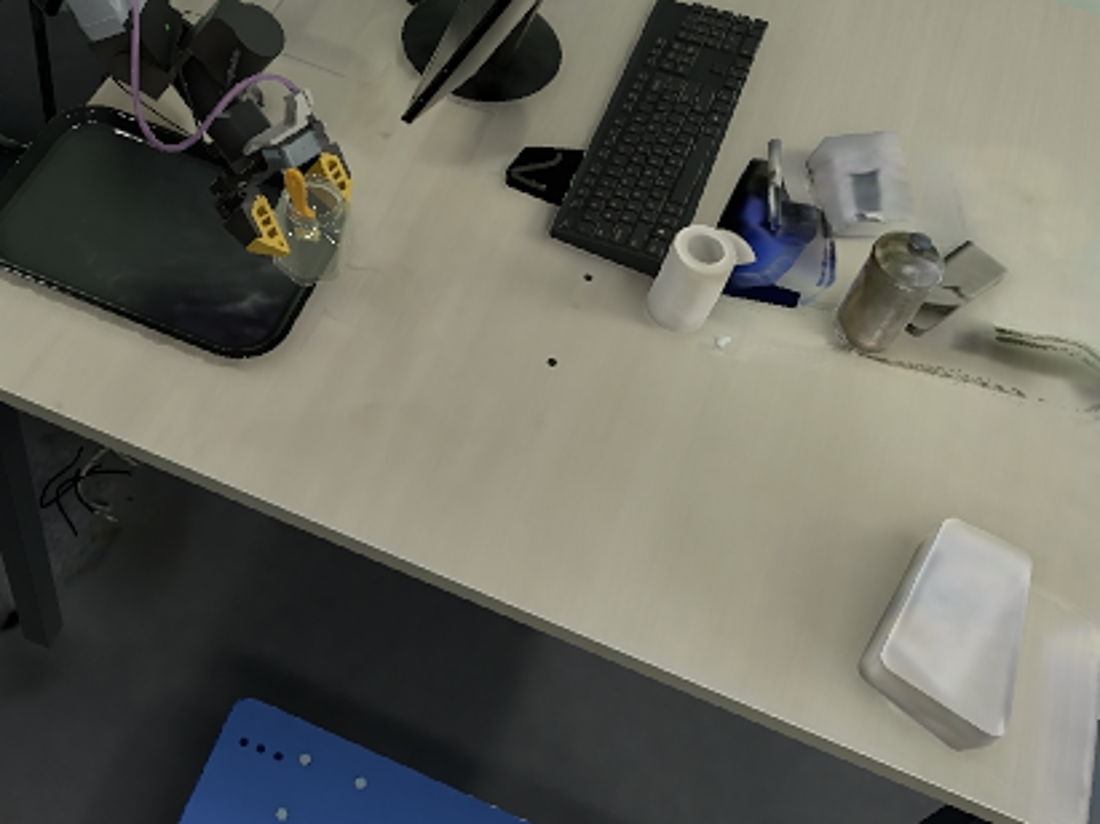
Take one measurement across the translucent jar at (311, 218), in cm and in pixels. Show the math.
Physical span ≈ 10.8 cm
Endpoints: (311, 173), (311, 283)
Span in the image = 283 - 173 = 110 px
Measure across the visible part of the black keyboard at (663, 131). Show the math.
Physical span ≈ 14.6 cm
Endpoints: (607, 105), (716, 156)
Span in the image = √((716 - 607)² + (156 - 105)²) = 120 px
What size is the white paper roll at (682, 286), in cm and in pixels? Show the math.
Physical span ≈ 12.2 cm
Endpoints: (655, 320), (729, 230)
Span in the image = √((729 - 655)² + (320 - 230)²) = 117 px
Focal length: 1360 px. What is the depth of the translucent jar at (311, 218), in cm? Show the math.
Depth = focal length · physical span / span in the image = 1360 · 10.8 / 110 = 133.5 cm
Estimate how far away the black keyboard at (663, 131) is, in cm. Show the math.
Depth = focal length · physical span / span in the image = 1360 · 14.6 / 120 = 165.5 cm
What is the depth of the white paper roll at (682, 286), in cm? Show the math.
Depth = focal length · physical span / span in the image = 1360 · 12.2 / 117 = 141.8 cm
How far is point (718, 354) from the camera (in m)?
1.450
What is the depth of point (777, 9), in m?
1.785
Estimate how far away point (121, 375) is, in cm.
134.0
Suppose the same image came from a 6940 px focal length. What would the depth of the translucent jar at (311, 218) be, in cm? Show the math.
Depth = focal length · physical span / span in the image = 6940 · 10.8 / 110 = 681.4 cm
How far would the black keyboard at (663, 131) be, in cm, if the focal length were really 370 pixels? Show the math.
Depth = focal length · physical span / span in the image = 370 · 14.6 / 120 = 45.0 cm
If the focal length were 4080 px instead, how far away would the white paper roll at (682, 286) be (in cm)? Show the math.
Depth = focal length · physical span / span in the image = 4080 · 12.2 / 117 = 425.4 cm
